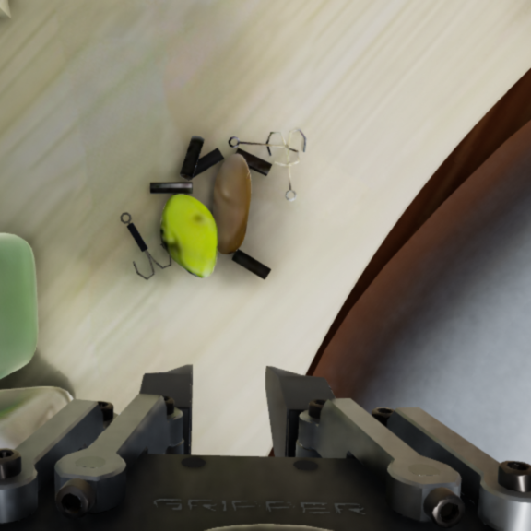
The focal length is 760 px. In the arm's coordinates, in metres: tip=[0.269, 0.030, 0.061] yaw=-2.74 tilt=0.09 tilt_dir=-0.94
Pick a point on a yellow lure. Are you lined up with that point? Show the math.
Yellow lure: at (190, 251)
Spot straight below the gripper: (225, 338)
Offset right in the image ≈ -0.016 m
Offset up in the image ≈ 0.035 m
Image right, in the arm's axes = (cos(yaw), sin(yaw)) = (cos(-2.74), sin(-2.74)) = (-0.920, -0.391)
Image up, in the arm's axes = (-sin(yaw), cos(yaw)) = (0.391, -0.920)
Move = offset right × image right + offset up × image up = -0.016 × (-0.920, -0.391) + 0.035 × (0.391, -0.920) = (0.028, -0.026) m
New position = tip + move = (0.269, 0.030) + (0.028, -0.026) = (0.297, 0.004) m
Distance to move = √(0.028² + (-0.026)²) = 0.038 m
Lined up (within 0.02 m)? 0.038 ≥ 0.02, so no
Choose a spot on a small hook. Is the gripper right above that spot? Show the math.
Small hook: at (142, 245)
Spot straight below the gripper: (225, 338)
Offset right in the image ≈ -0.035 m
Offset up in the image ≈ 0.036 m
Image right, in the arm's axes = (cos(yaw), sin(yaw)) = (cos(-2.74), sin(-2.74)) = (-0.920, -0.391)
Image up, in the arm's axes = (-sin(yaw), cos(yaw)) = (0.391, -0.920)
Move = offset right × image right + offset up × image up = -0.035 × (-0.920, -0.391) + 0.036 × (0.391, -0.920) = (0.046, -0.019) m
New position = tip + move = (0.269, 0.030) + (0.046, -0.019) = (0.315, 0.011) m
Distance to move = √(0.046² + (-0.019)²) = 0.050 m
Lined up (within 0.02 m)? 0.050 ≥ 0.02, so no
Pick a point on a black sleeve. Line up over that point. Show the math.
Black sleeve: at (239, 258)
Spot straight below the gripper: (225, 338)
Offset right in the image ≈ 0.004 m
Offset up in the image ≈ 0.032 m
Image right, in the arm's axes = (cos(yaw), sin(yaw)) = (cos(-2.74), sin(-2.74)) = (-0.920, -0.391)
Image up, in the arm's axes = (-sin(yaw), cos(yaw)) = (0.391, -0.920)
Move = offset right × image right + offset up × image up = 0.004 × (-0.920, -0.391) + 0.032 × (0.391, -0.920) = (0.009, -0.031) m
New position = tip + move = (0.269, 0.030) + (0.009, -0.031) = (0.278, -0.001) m
Distance to move = √(0.009² + (-0.031)²) = 0.032 m
Already lined up (within 0.02 m)? 0.032 ≥ 0.02, so no
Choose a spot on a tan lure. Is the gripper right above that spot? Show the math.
Tan lure: at (230, 186)
Spot straight below the gripper: (225, 338)
Offset right in the image ≈ -0.001 m
Offset up in the image ≈ 0.060 m
Image right, in the arm's axes = (cos(yaw), sin(yaw)) = (cos(-2.74), sin(-2.74)) = (-0.920, -0.391)
Image up, in the arm's axes = (-sin(yaw), cos(yaw)) = (0.391, -0.920)
Move = offset right × image right + offset up × image up = -0.001 × (-0.920, -0.391) + 0.060 × (0.391, -0.920) = (0.024, -0.055) m
New position = tip + move = (0.269, 0.030) + (0.024, -0.055) = (0.293, -0.025) m
Distance to move = √(0.024² + (-0.055)²) = 0.060 m
Lined up (within 0.02 m)? 0.060 ≥ 0.02, so no
